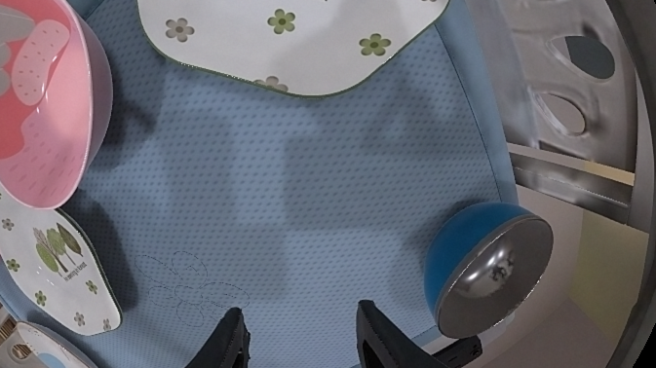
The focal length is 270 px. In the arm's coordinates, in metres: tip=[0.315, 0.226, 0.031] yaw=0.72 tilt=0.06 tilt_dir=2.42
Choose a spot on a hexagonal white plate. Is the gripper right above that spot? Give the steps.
Hexagonal white plate: pixel (46, 245)
Going straight down, the gripper lands at: (292, 197)
Gap right in the picture ≈ -0.263 m
Gap up in the picture ≈ -0.055 m
Picture right, in the arm's axes = (cos(yaw), sin(yaw)) = (cos(0.72), sin(0.72)) = (0.752, 0.659)
Picture up, in the arm's axes = (-sin(yaw), cos(yaw)) = (-0.659, 0.752)
Move = gap right · picture right + gap up · picture up = -0.263 · (0.752, 0.659) + (-0.055) · (-0.659, 0.752) = (-0.162, -0.215) m
New position = tip + move = (0.315, 0.226) + (-0.162, -0.215) = (0.153, 0.011) m
Length of the move = √((-0.162)² + (-0.215)²) = 0.269 m
Lined up (within 0.02 m)? 0.269 ≥ 0.02, so no
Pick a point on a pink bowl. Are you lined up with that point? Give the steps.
Pink bowl: pixel (49, 88)
Going straight down, the gripper lands at: (292, 197)
Gap right in the picture ≈ -0.188 m
Gap up in the picture ≈ 0.096 m
Picture right, in the arm's axes = (cos(yaw), sin(yaw)) = (cos(0.72), sin(0.72)) = (0.752, 0.659)
Picture up, in the arm's axes = (-sin(yaw), cos(yaw)) = (-0.659, 0.752)
Move = gap right · picture right + gap up · picture up = -0.188 · (0.752, 0.659) + 0.096 · (-0.659, 0.752) = (-0.205, -0.052) m
New position = tip + move = (0.315, 0.226) + (-0.205, -0.052) = (0.110, 0.174) m
Length of the move = √((-0.205)² + (-0.052)²) = 0.211 m
Lined up (within 0.02 m)? 0.211 ≥ 0.02, so no
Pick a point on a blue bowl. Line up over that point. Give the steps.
Blue bowl: pixel (469, 298)
Going straight down, the gripper lands at: (292, 197)
Gap right in the picture ≈ 0.162 m
Gap up in the picture ≈ -0.108 m
Picture right, in the arm's axes = (cos(yaw), sin(yaw)) = (cos(0.72), sin(0.72)) = (0.752, 0.659)
Picture up, in the arm's axes = (-sin(yaw), cos(yaw)) = (-0.659, 0.752)
Move = gap right · picture right + gap up · picture up = 0.162 · (0.752, 0.659) + (-0.108) · (-0.659, 0.752) = (0.193, 0.026) m
New position = tip + move = (0.315, 0.226) + (0.193, 0.026) = (0.508, 0.252) m
Length of the move = √(0.193² + 0.026²) = 0.195 m
Lined up to begin with (within 0.02 m)? 0.195 ≥ 0.02, so no
